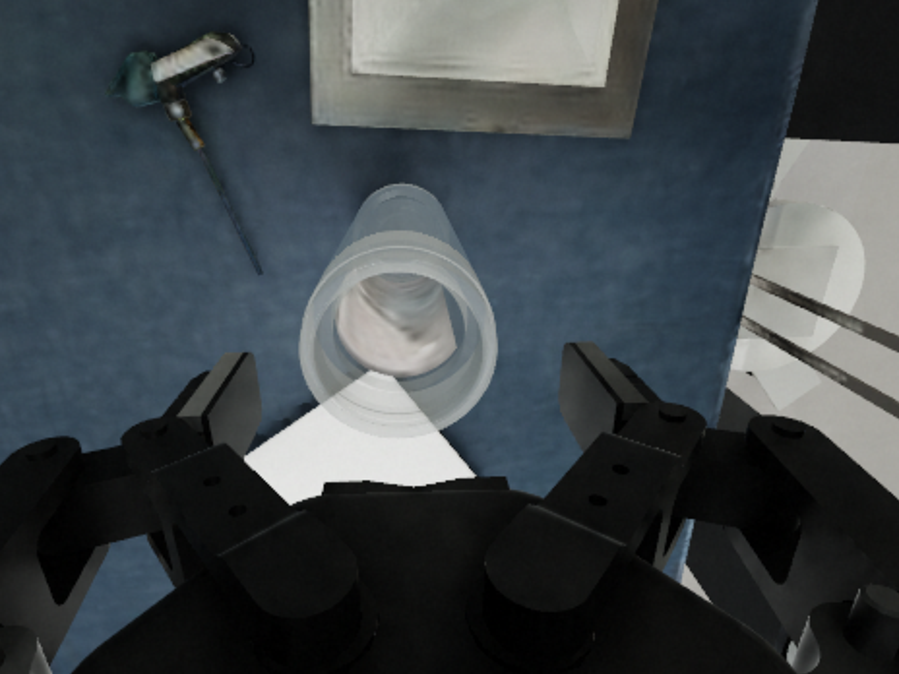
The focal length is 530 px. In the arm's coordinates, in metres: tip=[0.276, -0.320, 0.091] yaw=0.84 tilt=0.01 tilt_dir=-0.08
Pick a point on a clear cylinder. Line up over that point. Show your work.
Clear cylinder: at (378, 243)
Where the gripper would land: (399, 236)
Offset right in the picture ≈ -0.008 m
Offset up in the picture ≈ 0.031 m
Picture right, in the arm's axes = (cos(yaw), sin(yaw)) = (cos(0.84), sin(0.84)) = (0.667, 0.745)
Picture up, in the arm's axes = (-sin(yaw), cos(yaw)) = (-0.745, 0.667)
Move = offset right × picture right + offset up × picture up = -0.008 × (0.667, 0.745) + 0.031 × (-0.745, 0.667) = (-0.028, 0.015) m
Goal = tip + move = (0.276, -0.320) + (-0.028, 0.015) = (0.248, -0.305) m
Length of the move = √((-0.028)² + 0.015²) = 0.032 m
Lined up already (within 0.02 m)? 0.032 ≥ 0.02, so no
